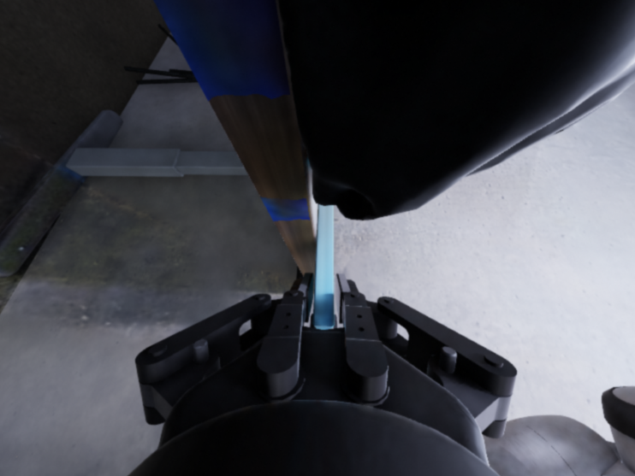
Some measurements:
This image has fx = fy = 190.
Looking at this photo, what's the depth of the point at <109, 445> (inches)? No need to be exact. That's 17in.
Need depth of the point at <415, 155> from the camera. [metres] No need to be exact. 0.03m, roughly.
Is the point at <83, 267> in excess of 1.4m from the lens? No
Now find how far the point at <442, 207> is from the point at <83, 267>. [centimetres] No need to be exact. It comes to 111cm.
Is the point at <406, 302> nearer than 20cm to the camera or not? No
